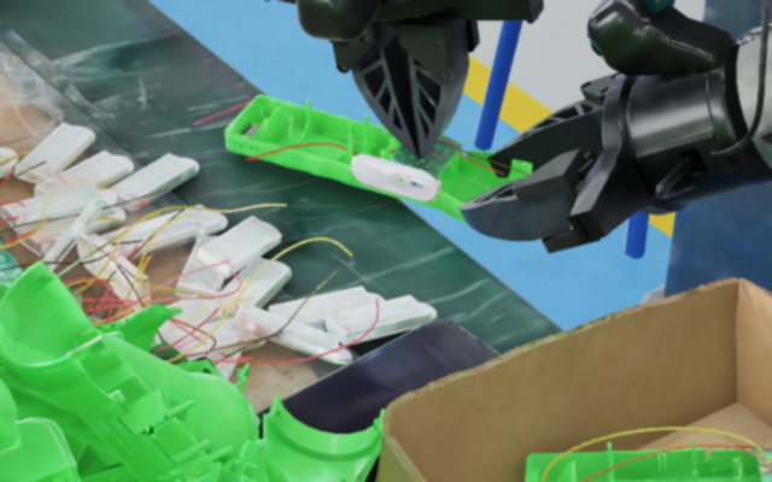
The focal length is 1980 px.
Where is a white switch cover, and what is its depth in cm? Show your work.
Position in the image: (372, 174)
Opposite edges: (351, 165), (437, 190)
Apparent size = √((437 − 351)² + (190 − 165)²) = 90 px
True size ≈ 5.0 cm
Depth = focal length × true size ÷ apparent size = 1980 × 5.0 ÷ 90 = 110.0 cm
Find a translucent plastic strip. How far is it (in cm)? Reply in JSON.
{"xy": [66, 240], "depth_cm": 97.1}
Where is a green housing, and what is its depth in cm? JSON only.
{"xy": [39, 345], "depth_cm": 70.7}
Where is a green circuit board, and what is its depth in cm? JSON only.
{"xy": [449, 151], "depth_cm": 105.1}
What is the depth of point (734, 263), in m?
1.11
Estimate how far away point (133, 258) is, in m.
0.98
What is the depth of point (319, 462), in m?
0.87
